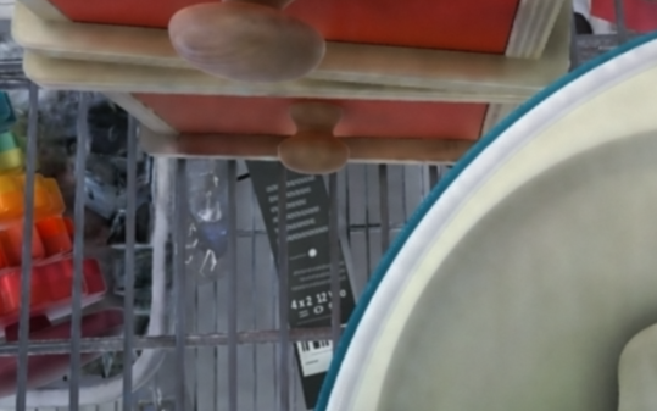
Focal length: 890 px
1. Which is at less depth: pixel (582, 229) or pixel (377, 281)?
pixel (377, 281)
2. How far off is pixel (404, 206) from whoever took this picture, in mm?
942
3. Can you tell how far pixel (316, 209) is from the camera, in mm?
828
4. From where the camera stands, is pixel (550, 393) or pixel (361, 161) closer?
pixel (550, 393)
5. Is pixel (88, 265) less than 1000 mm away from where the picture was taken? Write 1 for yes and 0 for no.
1
